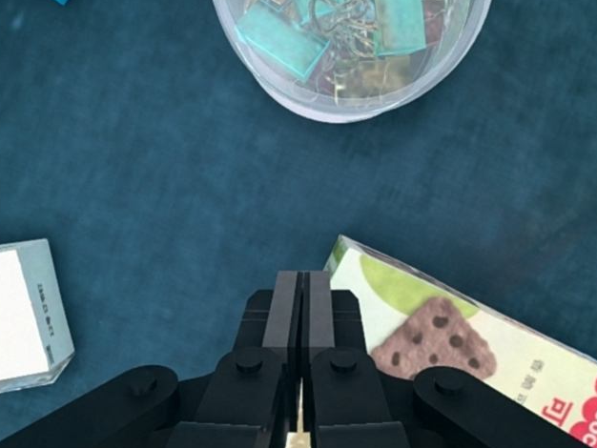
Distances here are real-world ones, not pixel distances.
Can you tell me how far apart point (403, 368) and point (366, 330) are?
0.024 meters

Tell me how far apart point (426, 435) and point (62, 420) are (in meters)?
0.059

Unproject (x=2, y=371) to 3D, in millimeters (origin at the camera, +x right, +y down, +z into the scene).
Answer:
(-135, 67, 236)

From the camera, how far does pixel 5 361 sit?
0.235 meters

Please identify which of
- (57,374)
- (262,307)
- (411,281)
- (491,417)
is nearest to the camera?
(491,417)

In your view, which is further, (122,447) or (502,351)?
(502,351)

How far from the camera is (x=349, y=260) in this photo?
21.0 cm

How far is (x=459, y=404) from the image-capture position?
0.082 metres

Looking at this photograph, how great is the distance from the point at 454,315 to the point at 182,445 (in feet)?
0.548

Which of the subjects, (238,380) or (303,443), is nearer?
(238,380)

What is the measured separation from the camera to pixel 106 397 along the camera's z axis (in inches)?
3.39

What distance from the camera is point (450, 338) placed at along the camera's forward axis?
21.4 cm

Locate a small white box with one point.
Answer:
(14,303)

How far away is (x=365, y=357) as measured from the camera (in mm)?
95

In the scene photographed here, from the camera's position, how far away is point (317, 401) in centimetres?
8.4

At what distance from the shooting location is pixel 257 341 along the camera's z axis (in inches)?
4.30

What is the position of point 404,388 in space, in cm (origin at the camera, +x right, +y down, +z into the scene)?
(2.0, 3.1, 9.4)
